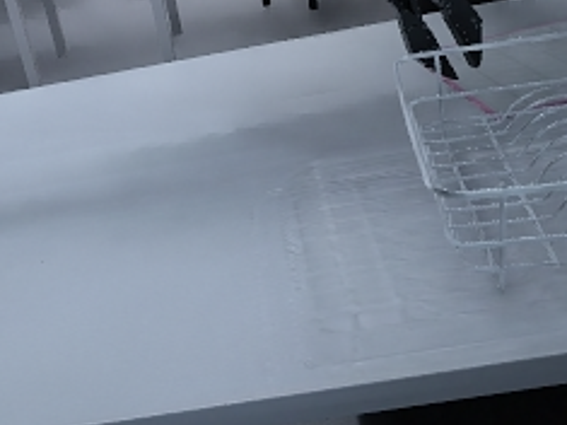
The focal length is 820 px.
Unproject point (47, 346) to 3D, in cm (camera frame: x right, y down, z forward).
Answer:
(-19.0, 10.5, 64.7)

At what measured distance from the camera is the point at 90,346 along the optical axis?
63.9cm

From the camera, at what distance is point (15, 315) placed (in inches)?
27.27

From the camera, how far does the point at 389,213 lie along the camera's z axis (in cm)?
75.2

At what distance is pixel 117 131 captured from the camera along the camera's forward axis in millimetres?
1035

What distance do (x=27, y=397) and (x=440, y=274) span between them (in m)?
0.33

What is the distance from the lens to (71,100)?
1177 mm

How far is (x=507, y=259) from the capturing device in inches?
26.17

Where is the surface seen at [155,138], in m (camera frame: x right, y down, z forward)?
(-0.160, -0.092, 0.993)

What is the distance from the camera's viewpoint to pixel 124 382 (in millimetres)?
596

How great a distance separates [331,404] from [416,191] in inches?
10.79

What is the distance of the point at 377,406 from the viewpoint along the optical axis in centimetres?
57.2

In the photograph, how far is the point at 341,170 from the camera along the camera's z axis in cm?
84.2

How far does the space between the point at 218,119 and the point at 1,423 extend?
530 mm

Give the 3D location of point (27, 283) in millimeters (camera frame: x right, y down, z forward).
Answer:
(-235, 64, 735)
